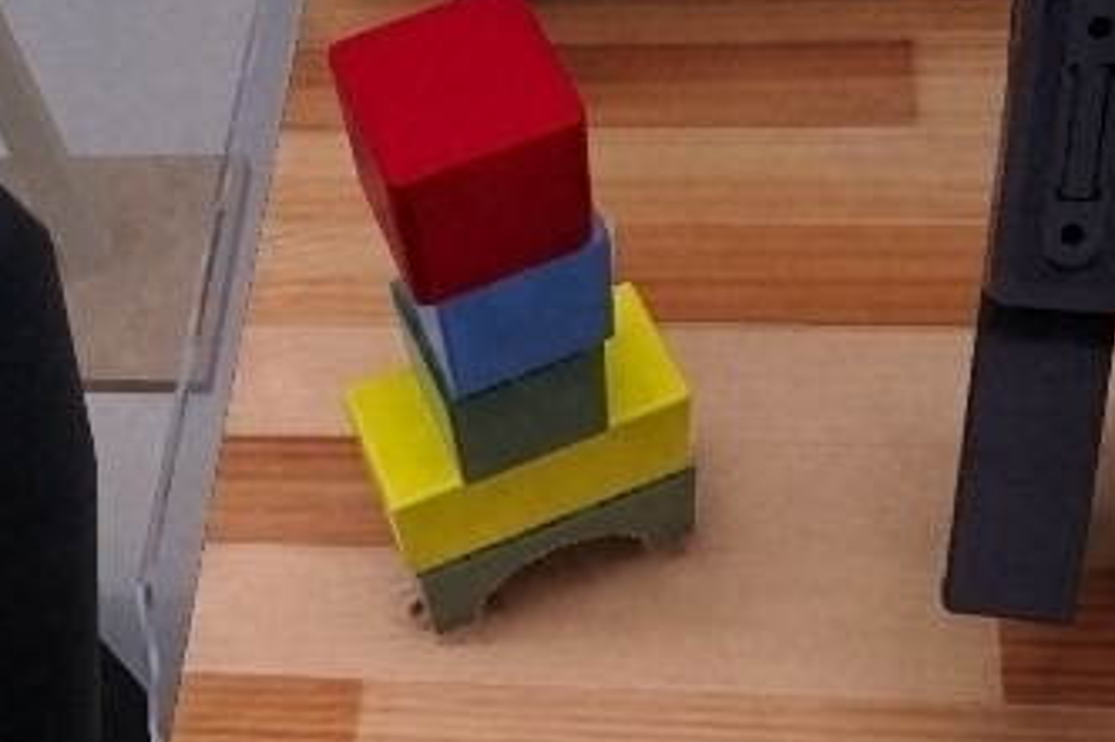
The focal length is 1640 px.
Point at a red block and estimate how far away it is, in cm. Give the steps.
Location: (481, 119)
Edges: (422, 10), (520, 272)
Size in the image = √((520 - 422)² + (272 - 10)²) = 280 px
Physical size ≈ 4.0 cm
Depth = focal length · physical size / size in the image = 1640 · 4.0 / 280 = 23.4 cm
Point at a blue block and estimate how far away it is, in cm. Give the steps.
Location: (478, 337)
Edges: (436, 358), (610, 265)
Size in the image = √((610 - 436)² + (358 - 265)²) = 197 px
Physical size ≈ 3.2 cm
Depth = focal length · physical size / size in the image = 1640 · 3.2 / 197 = 26.6 cm
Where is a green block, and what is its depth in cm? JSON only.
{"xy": [492, 448], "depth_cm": 28.9}
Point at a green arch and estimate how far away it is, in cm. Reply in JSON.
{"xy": [636, 515], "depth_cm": 33.5}
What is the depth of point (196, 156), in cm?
110.7
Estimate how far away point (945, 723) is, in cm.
32.9
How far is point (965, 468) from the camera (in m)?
0.261
